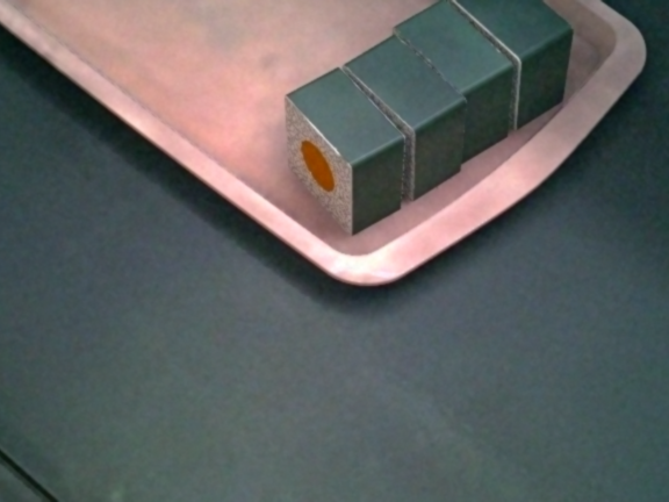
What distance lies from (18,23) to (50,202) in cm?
7.1

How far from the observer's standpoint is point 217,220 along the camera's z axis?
846mm

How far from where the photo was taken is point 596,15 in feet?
2.901

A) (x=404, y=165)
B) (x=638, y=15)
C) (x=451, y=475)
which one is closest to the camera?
(x=451, y=475)

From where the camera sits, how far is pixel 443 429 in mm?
795

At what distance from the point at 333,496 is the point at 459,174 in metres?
0.130

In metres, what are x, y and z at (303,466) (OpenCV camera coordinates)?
(-0.009, 0.066, 0.787)

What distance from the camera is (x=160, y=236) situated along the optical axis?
0.842 m

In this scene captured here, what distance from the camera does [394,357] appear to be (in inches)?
31.96

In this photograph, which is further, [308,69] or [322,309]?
[308,69]

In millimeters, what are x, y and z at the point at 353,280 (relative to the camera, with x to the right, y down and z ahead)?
(6, 9, 816)

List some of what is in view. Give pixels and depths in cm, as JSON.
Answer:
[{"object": "green block", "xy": [473, 70], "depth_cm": 83.1}]

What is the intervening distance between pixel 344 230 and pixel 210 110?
0.068 m

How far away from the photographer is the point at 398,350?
0.813 metres

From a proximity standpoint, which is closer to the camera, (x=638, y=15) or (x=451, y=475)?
(x=451, y=475)

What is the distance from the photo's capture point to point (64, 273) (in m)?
0.833

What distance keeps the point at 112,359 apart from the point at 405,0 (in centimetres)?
17.8

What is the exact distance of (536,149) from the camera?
0.849 meters
